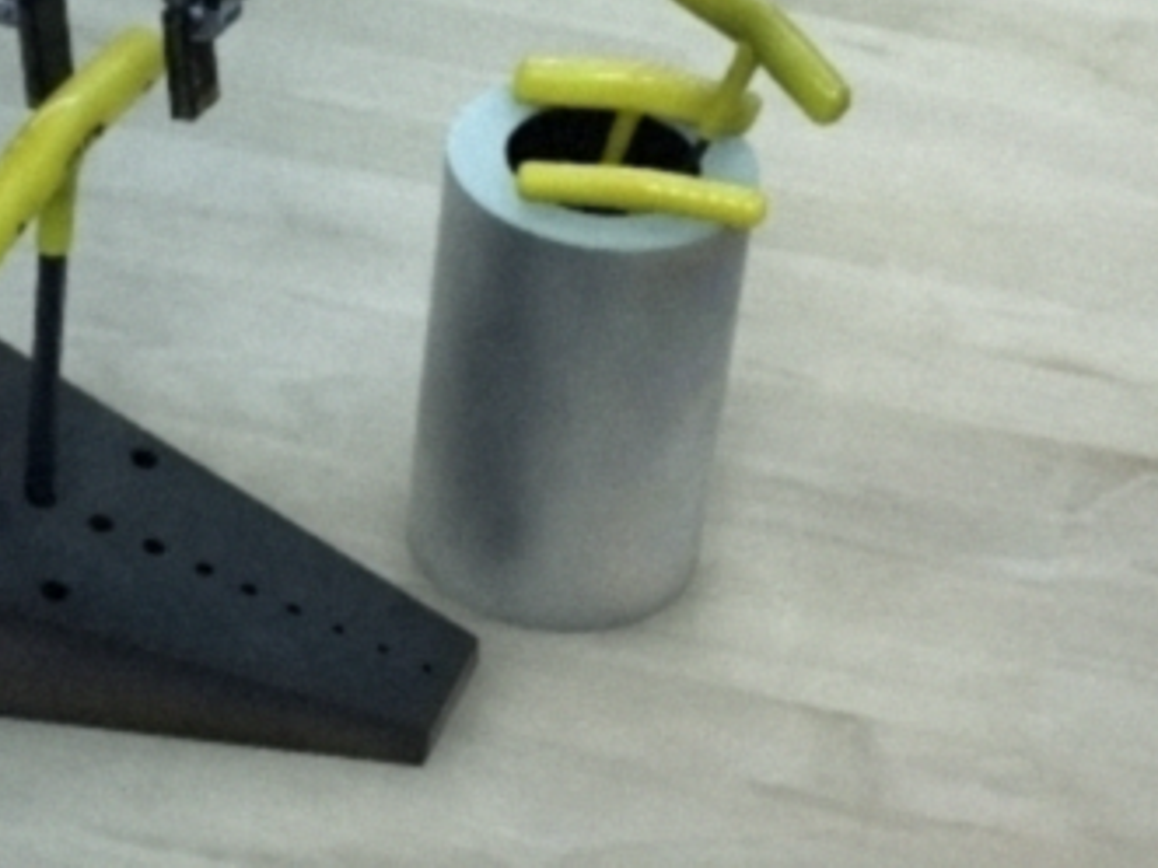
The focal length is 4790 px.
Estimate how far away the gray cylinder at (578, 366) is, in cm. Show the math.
Actual span ≈ 10.0 cm
Opposite edges: (423, 342), (727, 390)
Span in pixels = √((727 - 423)² + (390 - 342)²) = 308 px
Depth = focal length × actual span / span in pixels = 4790 × 10.0 / 308 = 155.5 cm
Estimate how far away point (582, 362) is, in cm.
152.1
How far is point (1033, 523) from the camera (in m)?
1.661
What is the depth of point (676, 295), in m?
1.515
